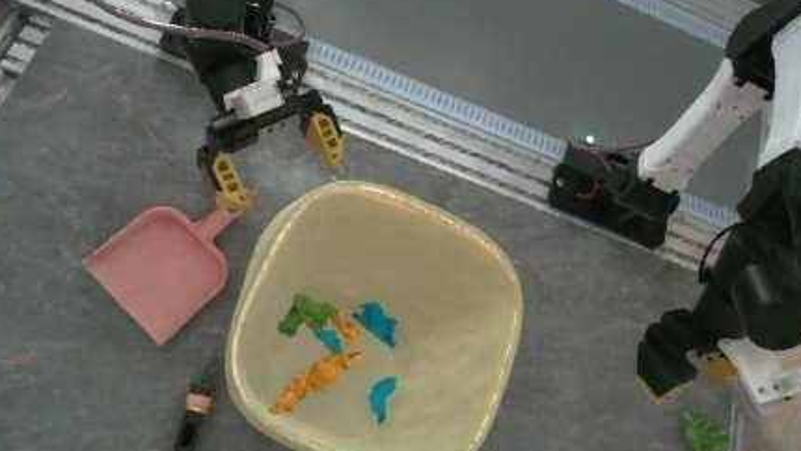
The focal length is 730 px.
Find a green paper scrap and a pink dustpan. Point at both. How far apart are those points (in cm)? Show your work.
Green paper scrap: pixel (710, 438), depth ≈ 102.1 cm
Pink dustpan: pixel (172, 287), depth ≈ 90.9 cm
Difference in the image plane ≈ 75.1 cm
Depth difference = 102.1 - 90.9 = 11.2 cm
Distance = √(difference in the image plane² + depth difference²) = √(75.1² + 11.2²) = 75.9 cm
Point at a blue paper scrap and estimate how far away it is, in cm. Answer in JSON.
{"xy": [382, 392], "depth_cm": 89.1}
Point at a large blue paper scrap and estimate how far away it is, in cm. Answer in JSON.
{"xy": [375, 325], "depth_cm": 91.5}
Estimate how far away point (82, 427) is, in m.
0.829
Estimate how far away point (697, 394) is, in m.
1.067
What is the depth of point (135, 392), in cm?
85.7
